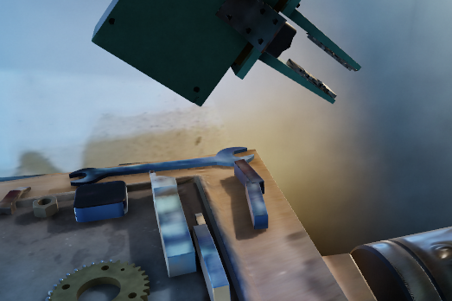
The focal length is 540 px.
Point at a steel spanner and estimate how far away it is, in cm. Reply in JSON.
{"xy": [92, 173], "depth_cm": 60.7}
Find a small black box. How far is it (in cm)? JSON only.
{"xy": [114, 192], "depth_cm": 54.4}
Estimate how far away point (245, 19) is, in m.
0.368
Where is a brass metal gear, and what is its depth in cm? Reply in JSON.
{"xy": [136, 289], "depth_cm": 42.8}
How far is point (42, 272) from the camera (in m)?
0.460
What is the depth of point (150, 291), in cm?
43.8
